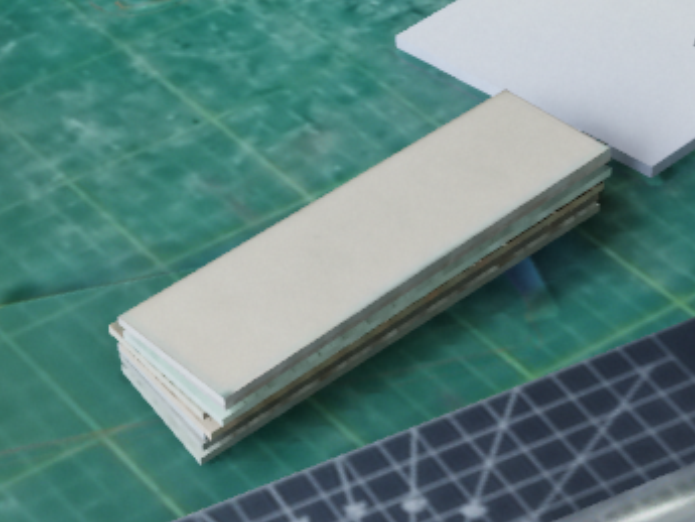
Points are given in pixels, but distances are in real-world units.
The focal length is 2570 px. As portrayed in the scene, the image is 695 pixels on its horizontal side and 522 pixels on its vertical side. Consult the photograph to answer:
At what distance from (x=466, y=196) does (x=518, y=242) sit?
20 millimetres

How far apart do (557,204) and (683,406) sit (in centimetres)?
8.5

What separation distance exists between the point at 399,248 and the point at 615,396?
73 millimetres

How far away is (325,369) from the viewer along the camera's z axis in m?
0.662

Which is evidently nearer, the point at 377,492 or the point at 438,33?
the point at 377,492

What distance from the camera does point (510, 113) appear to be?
71.6 centimetres

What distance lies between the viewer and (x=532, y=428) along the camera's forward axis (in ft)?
2.058

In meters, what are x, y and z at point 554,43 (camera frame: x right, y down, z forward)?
(0.063, -0.066, 0.778)

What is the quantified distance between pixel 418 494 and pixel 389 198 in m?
0.106

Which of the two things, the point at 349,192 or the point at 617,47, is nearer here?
the point at 349,192

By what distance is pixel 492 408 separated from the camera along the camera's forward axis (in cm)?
63.4

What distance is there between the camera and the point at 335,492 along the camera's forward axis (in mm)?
612

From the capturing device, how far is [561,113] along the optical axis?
0.748 meters

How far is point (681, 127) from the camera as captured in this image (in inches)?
29.16

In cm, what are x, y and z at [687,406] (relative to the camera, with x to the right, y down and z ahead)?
(8.4, 3.6, 63.1)

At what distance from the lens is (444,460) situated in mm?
619
